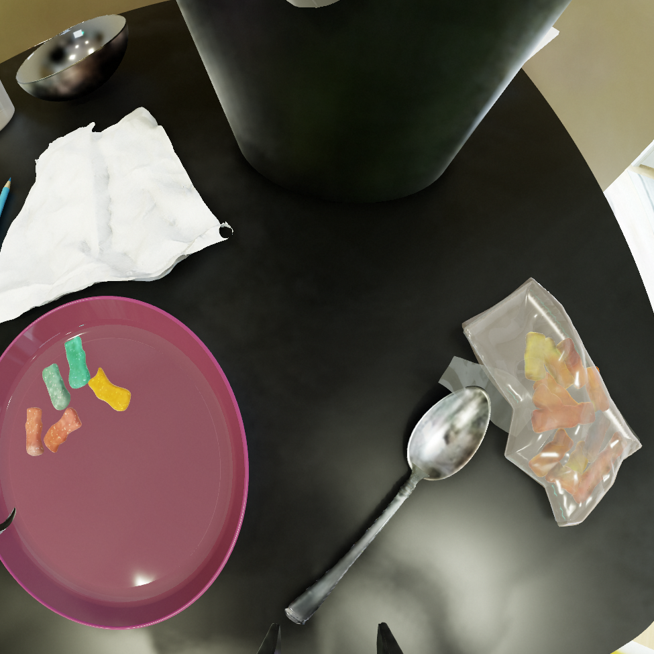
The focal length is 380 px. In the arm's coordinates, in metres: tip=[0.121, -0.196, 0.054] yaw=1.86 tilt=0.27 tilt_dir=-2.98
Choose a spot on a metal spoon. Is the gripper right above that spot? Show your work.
Metal spoon: at (465, 424)
Where the gripper would land: (323, 588)
Error right in the picture ≈ 0.078 m
Error up in the picture ≈ 0.086 m
Picture right, in the arm's axes = (cos(yaw), sin(yaw)) = (cos(1.86), sin(1.86)) = (-0.285, 0.958)
Picture up, in the arm's axes = (-sin(yaw), cos(yaw)) = (-0.958, -0.285)
Move = error right × picture right + error up × picture up = 0.078 × (-0.285, 0.958) + 0.086 × (-0.958, -0.285) = (-0.105, 0.050) m
Target = tip + move = (0.121, -0.196) + (-0.105, 0.050) = (0.016, -0.146) m
Distance to move = √((-0.105)² + 0.050²) = 0.116 m
Lined up (within 0.02 m)? 0.116 ≥ 0.02, so no
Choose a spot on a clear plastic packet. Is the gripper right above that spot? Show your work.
Clear plastic packet: at (578, 447)
Where the gripper would land: (323, 588)
Error right in the picture ≈ 0.143 m
Error up in the picture ≈ 0.070 m
Picture right, in the arm's axes = (cos(yaw), sin(yaw)) = (cos(1.86), sin(1.86)) = (-0.285, 0.958)
Picture up, in the arm's axes = (-sin(yaw), cos(yaw)) = (-0.958, -0.285)
Move = error right × picture right + error up × picture up = 0.143 × (-0.285, 0.958) + 0.070 × (-0.958, -0.285) = (-0.108, 0.117) m
Target = tip + move = (0.121, -0.196) + (-0.108, 0.117) = (0.013, -0.079) m
Distance to move = √((-0.108)² + 0.117²) = 0.159 m
Lined up (within 0.02 m)? 0.159 ≥ 0.02, so no
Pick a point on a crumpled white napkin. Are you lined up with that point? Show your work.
Crumpled white napkin: at (113, 208)
Where the gripper would land: (323, 588)
Error right in the picture ≈ -0.148 m
Error up in the picture ≈ 0.231 m
Picture right, in the arm's axes = (cos(yaw), sin(yaw)) = (cos(1.86), sin(1.86)) = (-0.285, 0.958)
Picture up, in the arm's axes = (-sin(yaw), cos(yaw)) = (-0.958, -0.285)
Move = error right × picture right + error up × picture up = -0.148 × (-0.285, 0.958) + 0.231 × (-0.958, -0.285) = (-0.179, -0.208) m
Target = tip + move = (0.121, -0.196) + (-0.179, -0.208) = (-0.058, -0.404) m
Distance to move = √((-0.179)² + (-0.208)²) = 0.274 m
Lined up (within 0.02 m)? 0.274 ≥ 0.02, so no
